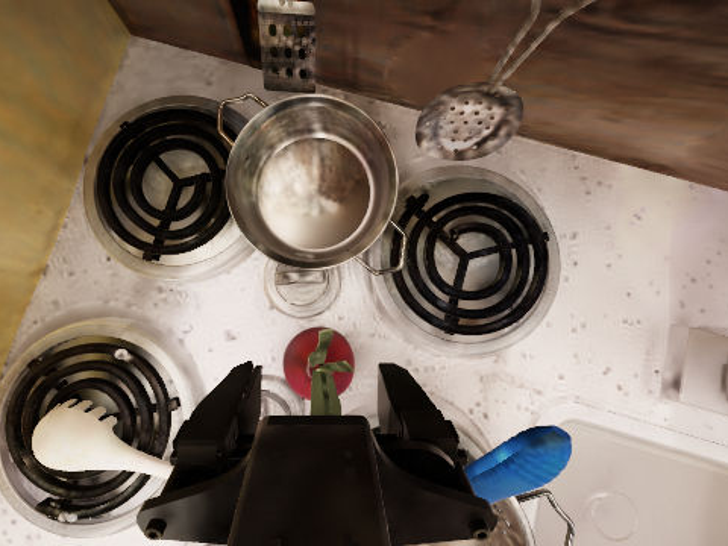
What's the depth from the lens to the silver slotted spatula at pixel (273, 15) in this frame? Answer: approximately 0.134 m
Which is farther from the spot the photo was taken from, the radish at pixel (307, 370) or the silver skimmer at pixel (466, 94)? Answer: the radish
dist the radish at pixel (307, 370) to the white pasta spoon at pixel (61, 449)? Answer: approximately 0.137 m
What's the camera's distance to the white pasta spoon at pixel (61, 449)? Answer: approximately 0.149 m
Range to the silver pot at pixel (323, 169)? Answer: approximately 0.207 m
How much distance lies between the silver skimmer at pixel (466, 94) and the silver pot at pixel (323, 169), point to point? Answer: approximately 0.095 m
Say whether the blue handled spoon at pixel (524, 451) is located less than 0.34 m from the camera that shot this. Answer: yes
